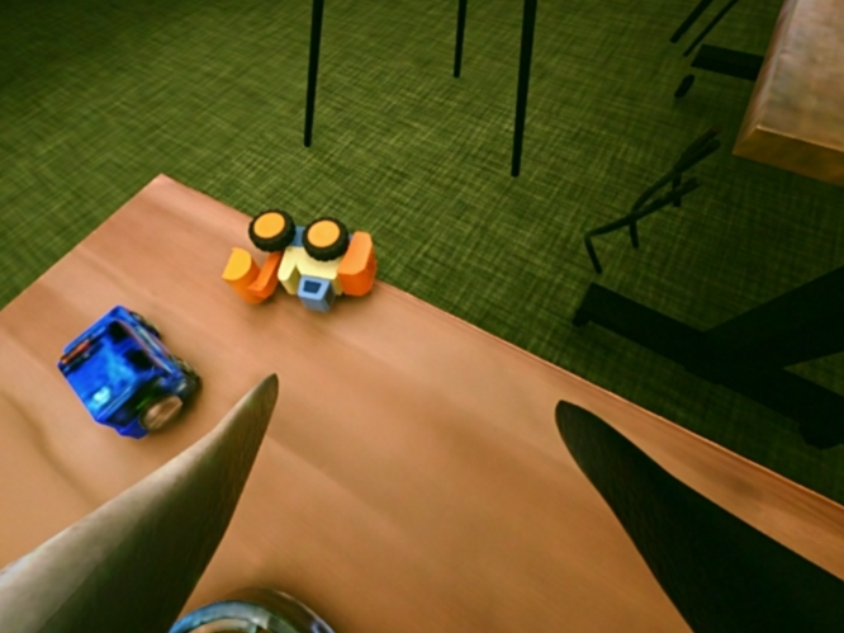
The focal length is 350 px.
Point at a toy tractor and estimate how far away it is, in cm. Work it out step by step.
Pixel: (340, 264)
Opposite edges: (233, 252), (376, 269)
Apparent size = √((376 - 233)² + (269 - 252)²) = 144 px
True size ≈ 10.5 cm
Depth = focal length × true size / apparent size = 350 × 10.5 / 144 = 25.5 cm
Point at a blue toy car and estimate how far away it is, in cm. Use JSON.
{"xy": [99, 359], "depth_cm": 21.9}
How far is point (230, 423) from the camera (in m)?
0.081
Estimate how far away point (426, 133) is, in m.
1.060
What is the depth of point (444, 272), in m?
0.820
